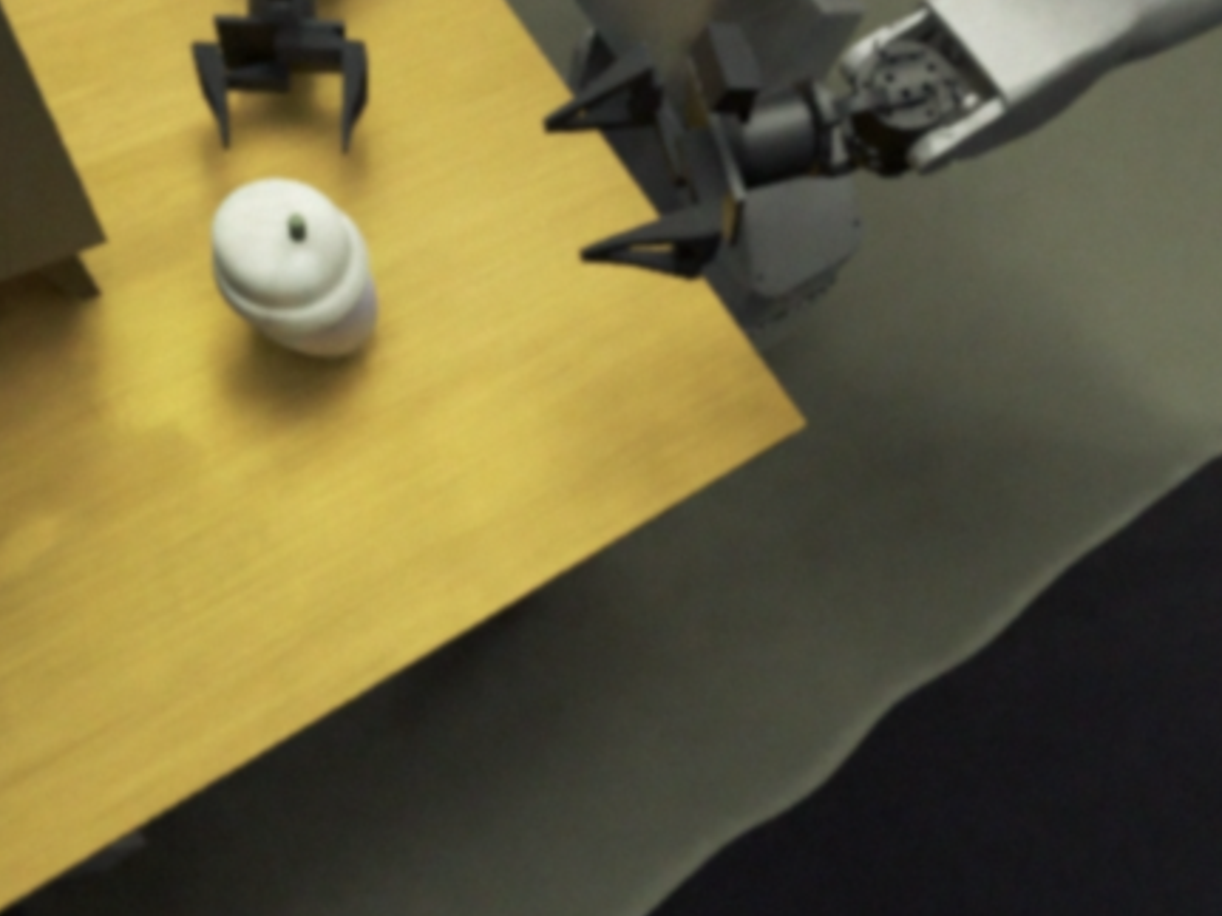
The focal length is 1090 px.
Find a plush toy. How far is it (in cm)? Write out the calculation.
Position in the image: (318, 262)
Opposite edges: (246, 320), (348, 218)
Span in pixels = sqrt((348 - 246)^2 + (320 - 218)^2) = 144 px
Actual span ≈ 10.6 cm
Depth = focal length * actual span / span in pixels = 1090 * 10.6 / 144 = 80.2 cm
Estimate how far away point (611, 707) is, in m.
1.606
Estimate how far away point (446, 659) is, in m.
1.575
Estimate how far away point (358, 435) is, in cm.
90.1
